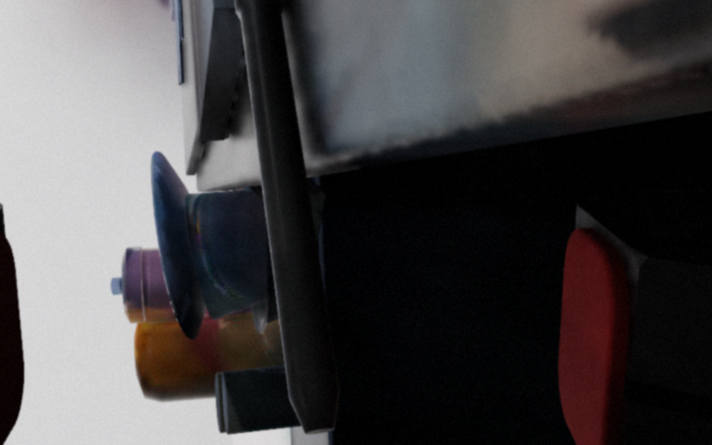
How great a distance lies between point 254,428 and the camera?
0.94m

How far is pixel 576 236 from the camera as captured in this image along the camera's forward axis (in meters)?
0.13

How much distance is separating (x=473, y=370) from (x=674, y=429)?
1.982 feet

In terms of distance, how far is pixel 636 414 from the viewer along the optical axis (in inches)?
4.17

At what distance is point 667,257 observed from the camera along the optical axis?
101 millimetres

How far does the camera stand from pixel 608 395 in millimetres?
108

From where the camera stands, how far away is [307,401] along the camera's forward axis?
12.7cm

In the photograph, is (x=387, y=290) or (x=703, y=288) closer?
(x=703, y=288)

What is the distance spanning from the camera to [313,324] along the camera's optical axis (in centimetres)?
13.1

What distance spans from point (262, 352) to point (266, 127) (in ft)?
3.28

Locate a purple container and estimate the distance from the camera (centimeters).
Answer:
[131, 282], 101.4 centimeters

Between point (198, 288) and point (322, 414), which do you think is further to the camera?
point (198, 288)

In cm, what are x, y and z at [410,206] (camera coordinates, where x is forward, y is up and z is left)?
(67.4, 1.4, -4.8)

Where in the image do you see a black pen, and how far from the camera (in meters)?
(287, 266), 0.135 meters

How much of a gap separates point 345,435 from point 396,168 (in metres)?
0.24

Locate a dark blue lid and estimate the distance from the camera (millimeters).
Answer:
(172, 238), 737 millimeters

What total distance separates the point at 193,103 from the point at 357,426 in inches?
14.77

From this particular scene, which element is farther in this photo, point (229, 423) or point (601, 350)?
point (229, 423)

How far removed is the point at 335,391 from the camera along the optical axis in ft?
0.42

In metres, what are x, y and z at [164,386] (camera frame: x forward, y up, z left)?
(1.089, -0.237, 0.277)
